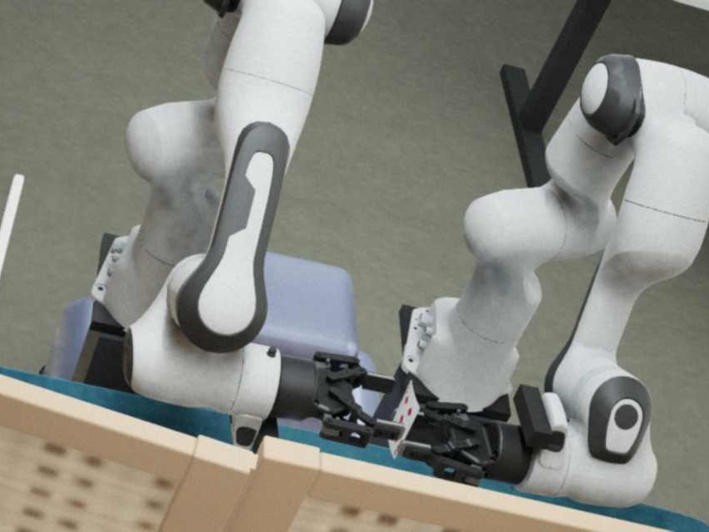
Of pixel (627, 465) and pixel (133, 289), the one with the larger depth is pixel (133, 289).
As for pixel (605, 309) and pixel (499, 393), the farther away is pixel (499, 393).
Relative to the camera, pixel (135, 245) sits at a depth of 2.27 m.
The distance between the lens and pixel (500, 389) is 2.46 m.
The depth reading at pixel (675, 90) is 1.96 m.
